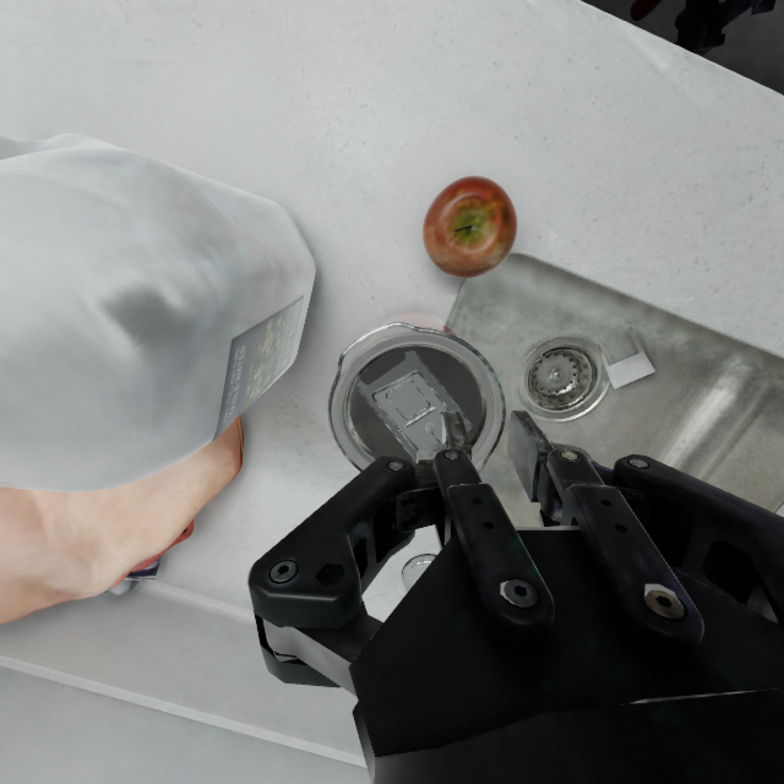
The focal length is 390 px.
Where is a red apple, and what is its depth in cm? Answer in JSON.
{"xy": [471, 203], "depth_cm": 24.4}
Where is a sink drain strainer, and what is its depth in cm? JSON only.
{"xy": [557, 366], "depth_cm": 51.7}
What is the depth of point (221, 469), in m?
0.356
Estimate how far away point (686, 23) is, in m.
0.401
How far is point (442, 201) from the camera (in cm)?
24.6
